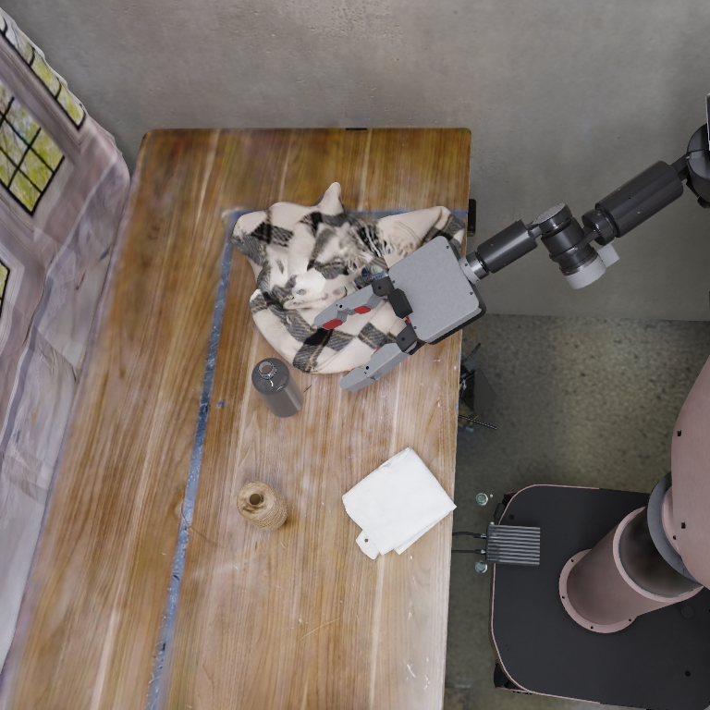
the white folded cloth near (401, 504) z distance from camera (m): 1.29
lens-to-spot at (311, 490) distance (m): 1.34
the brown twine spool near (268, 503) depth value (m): 1.23
